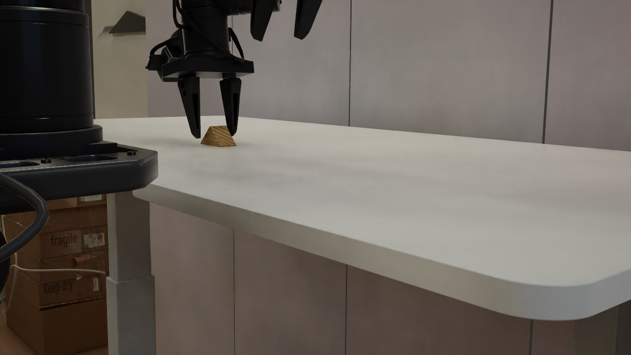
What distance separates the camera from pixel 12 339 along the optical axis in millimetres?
2165

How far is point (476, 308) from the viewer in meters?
1.053

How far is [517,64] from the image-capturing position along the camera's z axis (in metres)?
0.959

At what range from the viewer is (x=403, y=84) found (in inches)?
44.46

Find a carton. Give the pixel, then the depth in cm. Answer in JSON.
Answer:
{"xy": [25, 288], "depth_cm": 206.4}

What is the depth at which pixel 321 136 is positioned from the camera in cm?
100.3

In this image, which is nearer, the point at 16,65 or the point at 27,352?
the point at 16,65

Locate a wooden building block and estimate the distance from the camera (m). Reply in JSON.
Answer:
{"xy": [214, 138], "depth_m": 0.840}

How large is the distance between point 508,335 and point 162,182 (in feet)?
2.169

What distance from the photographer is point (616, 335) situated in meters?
0.536

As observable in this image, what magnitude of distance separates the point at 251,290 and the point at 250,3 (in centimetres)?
86.1

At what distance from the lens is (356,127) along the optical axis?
1.209 m

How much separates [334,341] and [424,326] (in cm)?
24.9

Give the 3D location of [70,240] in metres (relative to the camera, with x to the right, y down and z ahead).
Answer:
(-0.731, 0.188, 2.014)

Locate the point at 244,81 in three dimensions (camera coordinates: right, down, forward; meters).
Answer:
(-0.158, -0.215, 1.504)

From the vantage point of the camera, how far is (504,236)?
372 mm

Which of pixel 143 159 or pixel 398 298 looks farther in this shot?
pixel 398 298

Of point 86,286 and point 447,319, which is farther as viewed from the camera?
point 86,286

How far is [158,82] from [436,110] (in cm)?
95.9
